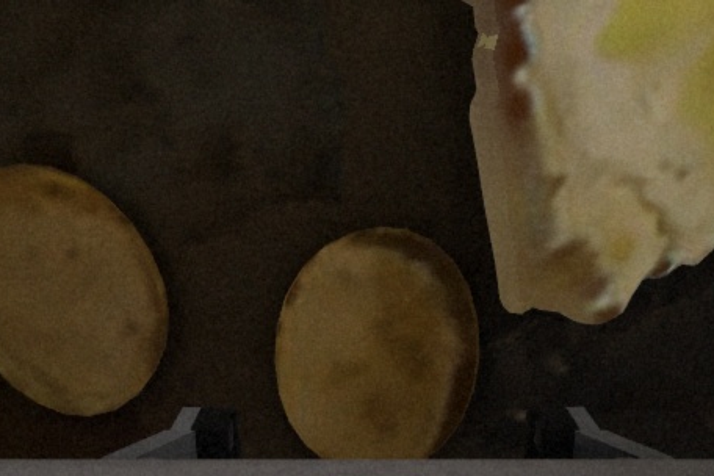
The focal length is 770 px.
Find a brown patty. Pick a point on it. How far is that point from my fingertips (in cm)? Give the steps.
Where the fingertips would meet: pixel (382, 429), depth ≈ 20.9 cm
Brown patty: pixel (348, 385), depth ≈ 26.7 cm
Forward = object depth − fingertip depth = 26.7 − 20.9 = 5.8 cm
Right of the fingertips ≈ -1.0 cm
Down from the fingertips ≈ -0.6 cm
Distance = √(forward² + right² + down²) = √(5.8² + (-1.0)² + (-0.6)²) = 5.9 cm
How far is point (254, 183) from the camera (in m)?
0.257
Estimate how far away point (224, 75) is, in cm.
24.7
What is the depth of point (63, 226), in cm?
25.0
